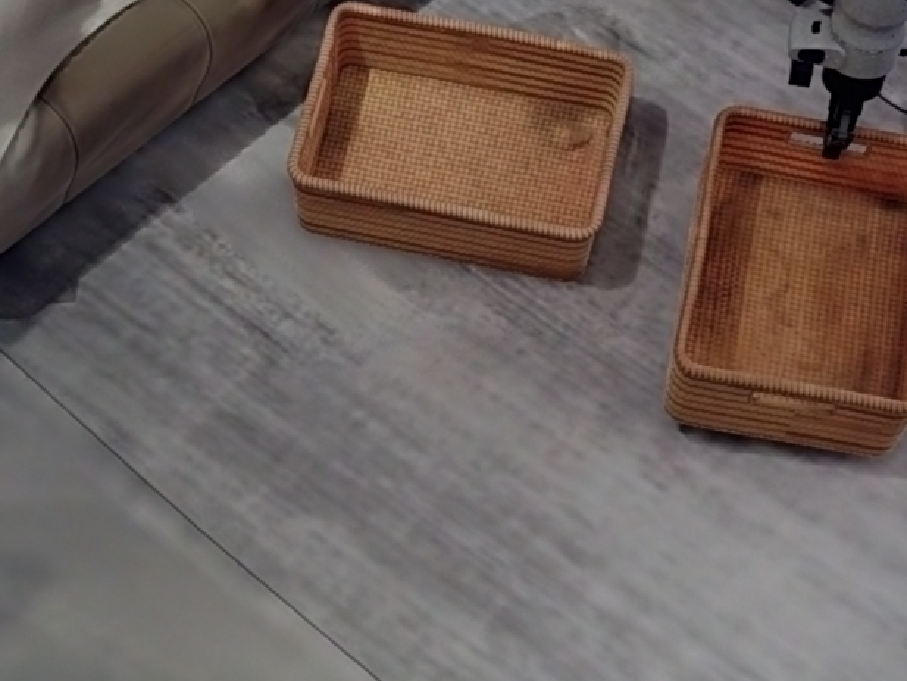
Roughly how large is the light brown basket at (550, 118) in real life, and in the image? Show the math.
Real size ≈ 39.8 cm
Opposite edges: (302, 110), (612, 172)
Apparent size = √((612 − 302)² + (172 − 110)²) = 316 px
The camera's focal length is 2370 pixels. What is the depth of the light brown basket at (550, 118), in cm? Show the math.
Depth = focal length × real size / apparent size = 2370 × 39.8 / 316 = 298.5 cm
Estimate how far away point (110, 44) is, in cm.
288.2
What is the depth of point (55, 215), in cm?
305.8
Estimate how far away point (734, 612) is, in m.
2.782
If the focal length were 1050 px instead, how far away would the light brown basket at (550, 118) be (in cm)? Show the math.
Depth = focal length × real size / apparent size = 1050 × 39.8 / 316 = 132.2 cm
